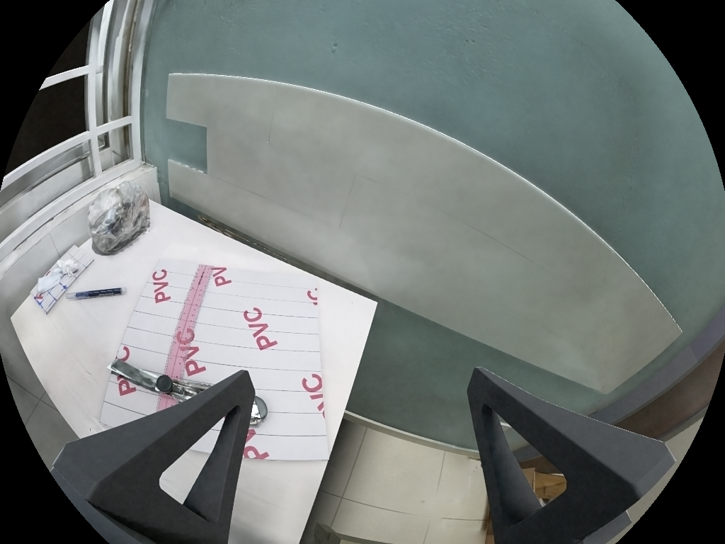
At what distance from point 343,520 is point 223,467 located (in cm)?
102.9

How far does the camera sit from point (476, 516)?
69.9cm

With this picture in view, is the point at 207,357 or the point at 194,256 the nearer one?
the point at 207,357

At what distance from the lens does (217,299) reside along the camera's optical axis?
354mm

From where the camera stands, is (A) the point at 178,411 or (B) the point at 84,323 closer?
(A) the point at 178,411

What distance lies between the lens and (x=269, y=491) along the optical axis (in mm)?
198

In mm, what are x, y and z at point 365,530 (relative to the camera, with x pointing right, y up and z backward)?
(12, -978, -613)

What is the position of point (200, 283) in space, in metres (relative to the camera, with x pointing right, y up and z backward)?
(-0.265, -0.019, -0.360)

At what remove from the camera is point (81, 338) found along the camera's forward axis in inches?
8.20

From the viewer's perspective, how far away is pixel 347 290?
46.2 centimetres

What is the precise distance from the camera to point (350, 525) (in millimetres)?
619

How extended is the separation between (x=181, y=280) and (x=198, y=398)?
38.5 cm

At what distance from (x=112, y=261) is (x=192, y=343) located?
267 mm

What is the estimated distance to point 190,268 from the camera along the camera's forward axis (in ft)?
1.234

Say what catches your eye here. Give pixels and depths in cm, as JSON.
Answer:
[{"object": "small white grid board", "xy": [78, 255], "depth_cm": 28.3}, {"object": "pink plastic ruler", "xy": [183, 338], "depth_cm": 28.7}]

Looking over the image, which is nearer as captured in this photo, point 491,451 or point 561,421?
point 561,421

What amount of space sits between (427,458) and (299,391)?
3.203 feet

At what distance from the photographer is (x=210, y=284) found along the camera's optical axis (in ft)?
1.211
